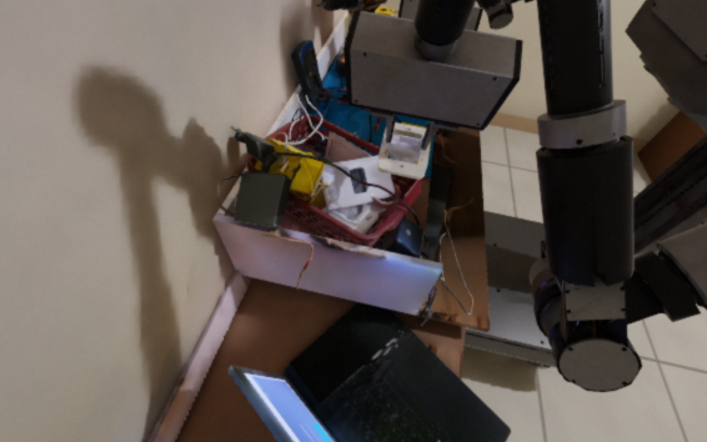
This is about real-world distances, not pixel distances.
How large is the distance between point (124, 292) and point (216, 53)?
0.304 m

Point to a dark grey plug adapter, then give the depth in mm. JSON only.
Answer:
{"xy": [264, 154], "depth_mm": 470}

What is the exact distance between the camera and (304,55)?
0.636 meters

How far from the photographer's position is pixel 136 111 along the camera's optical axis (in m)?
0.309

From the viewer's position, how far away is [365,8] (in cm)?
74.3

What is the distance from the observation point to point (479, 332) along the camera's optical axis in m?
0.970

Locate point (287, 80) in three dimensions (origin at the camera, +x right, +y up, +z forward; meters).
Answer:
(-0.135, 0.295, 0.661)

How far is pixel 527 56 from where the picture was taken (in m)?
1.838

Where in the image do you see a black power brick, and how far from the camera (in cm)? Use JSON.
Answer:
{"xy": [256, 204], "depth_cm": 46.2}

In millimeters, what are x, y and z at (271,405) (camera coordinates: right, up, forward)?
(-94, -214, 384)

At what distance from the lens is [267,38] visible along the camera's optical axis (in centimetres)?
53.2

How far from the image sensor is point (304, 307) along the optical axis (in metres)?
0.652

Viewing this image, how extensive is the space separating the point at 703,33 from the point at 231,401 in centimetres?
92.4

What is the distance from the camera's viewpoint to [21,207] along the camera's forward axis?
0.766ft

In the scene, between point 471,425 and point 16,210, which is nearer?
point 16,210

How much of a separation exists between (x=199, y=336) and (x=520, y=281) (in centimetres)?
98.9

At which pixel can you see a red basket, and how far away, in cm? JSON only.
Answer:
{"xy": [389, 225], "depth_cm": 46.7}

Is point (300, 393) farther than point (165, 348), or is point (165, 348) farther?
point (300, 393)

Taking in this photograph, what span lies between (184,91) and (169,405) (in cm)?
43.3

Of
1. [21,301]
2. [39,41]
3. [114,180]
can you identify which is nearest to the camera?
[39,41]
